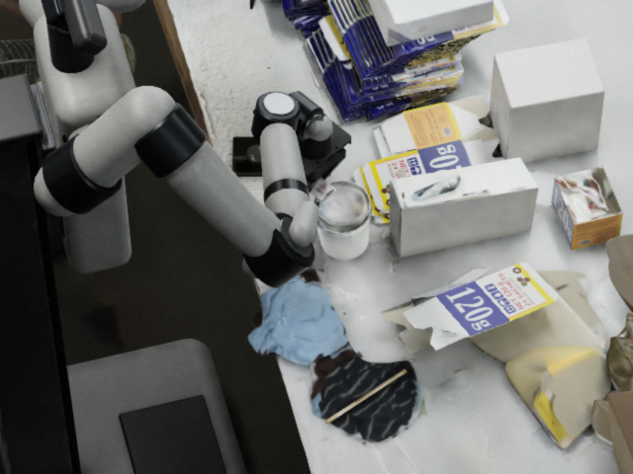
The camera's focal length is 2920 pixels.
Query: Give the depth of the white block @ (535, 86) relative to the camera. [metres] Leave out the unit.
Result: 4.48
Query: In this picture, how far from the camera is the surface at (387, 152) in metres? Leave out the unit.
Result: 4.58
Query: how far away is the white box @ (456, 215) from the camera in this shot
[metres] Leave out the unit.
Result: 4.43
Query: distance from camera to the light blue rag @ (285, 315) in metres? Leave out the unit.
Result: 4.41
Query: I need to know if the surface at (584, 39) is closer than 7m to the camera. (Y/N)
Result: Y
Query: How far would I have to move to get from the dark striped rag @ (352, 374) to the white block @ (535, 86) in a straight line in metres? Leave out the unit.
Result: 0.54
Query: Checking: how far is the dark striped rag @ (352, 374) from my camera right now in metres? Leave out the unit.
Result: 4.36
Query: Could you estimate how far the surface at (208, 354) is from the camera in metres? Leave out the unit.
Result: 5.07
